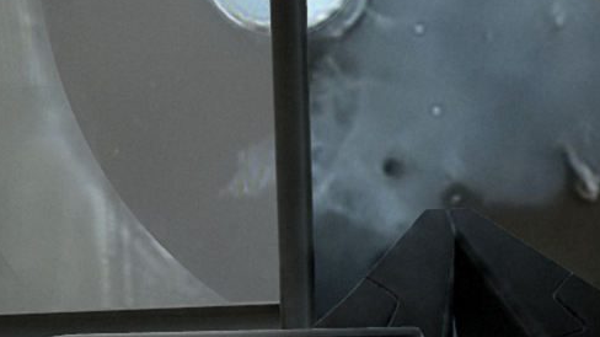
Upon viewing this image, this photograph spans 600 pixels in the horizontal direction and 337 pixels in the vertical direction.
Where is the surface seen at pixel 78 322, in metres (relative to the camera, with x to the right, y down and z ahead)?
(-0.035, 0.024, 0.110)

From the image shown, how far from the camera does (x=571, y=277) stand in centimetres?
7.4

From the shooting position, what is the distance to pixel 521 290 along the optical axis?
0.233 ft

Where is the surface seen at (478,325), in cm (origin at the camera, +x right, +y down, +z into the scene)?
(2.5, 2.2, 8.5)

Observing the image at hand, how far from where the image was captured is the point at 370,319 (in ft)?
0.222

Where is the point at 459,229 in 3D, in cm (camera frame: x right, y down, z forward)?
(2.5, 1.0, 9.6)

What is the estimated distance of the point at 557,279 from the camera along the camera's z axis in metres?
0.073

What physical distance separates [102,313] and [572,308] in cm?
7.5

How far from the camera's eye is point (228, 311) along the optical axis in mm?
106

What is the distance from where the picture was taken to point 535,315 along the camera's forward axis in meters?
0.065

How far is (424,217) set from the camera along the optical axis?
10.3cm

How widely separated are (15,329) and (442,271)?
2.83 inches

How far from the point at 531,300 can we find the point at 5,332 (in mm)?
85

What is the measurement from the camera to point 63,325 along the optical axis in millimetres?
110

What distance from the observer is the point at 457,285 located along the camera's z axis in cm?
9.7
